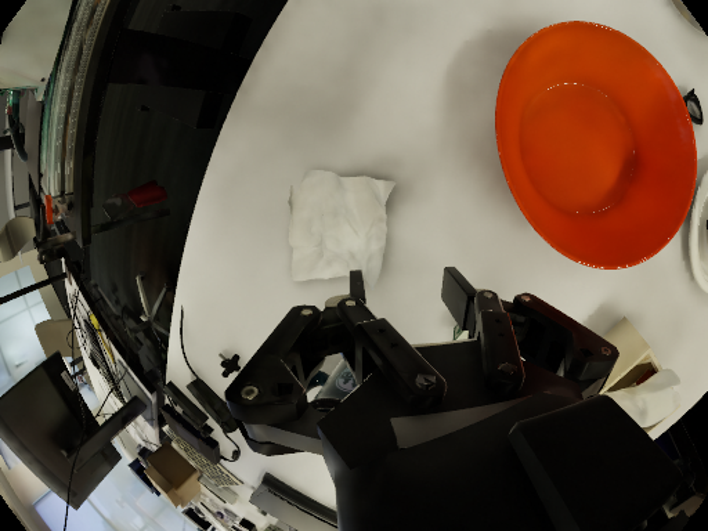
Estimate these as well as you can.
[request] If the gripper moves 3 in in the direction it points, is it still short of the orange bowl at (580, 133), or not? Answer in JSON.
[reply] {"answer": false}
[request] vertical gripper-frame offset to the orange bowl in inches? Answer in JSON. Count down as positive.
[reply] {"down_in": -4.4}
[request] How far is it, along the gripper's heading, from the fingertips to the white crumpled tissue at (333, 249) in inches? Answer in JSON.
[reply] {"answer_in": 4.6}
